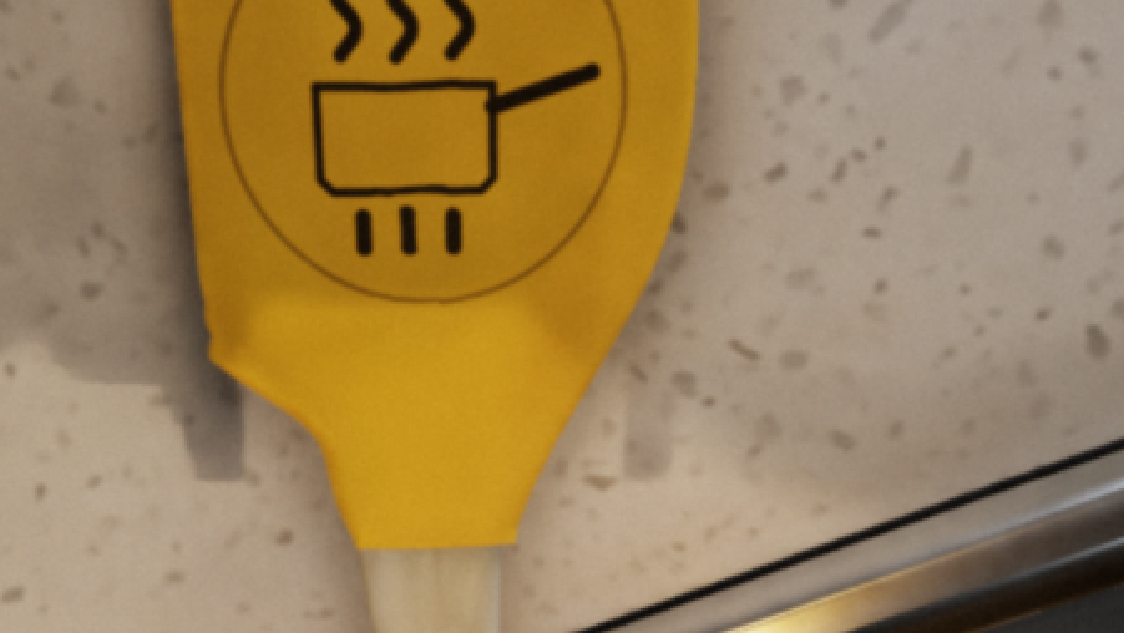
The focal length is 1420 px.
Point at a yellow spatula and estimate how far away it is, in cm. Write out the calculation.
Location: (427, 223)
Opposite edges: (204, 319), (652, 273)
Size in the image = √((652 - 204)² + (319 - 273)²) = 450 px
Physical size ≈ 5.8 cm
Depth = focal length × physical size / size in the image = 1420 × 5.8 / 450 = 18.3 cm
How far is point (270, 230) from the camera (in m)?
0.176
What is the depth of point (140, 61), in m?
0.178
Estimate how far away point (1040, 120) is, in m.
0.182
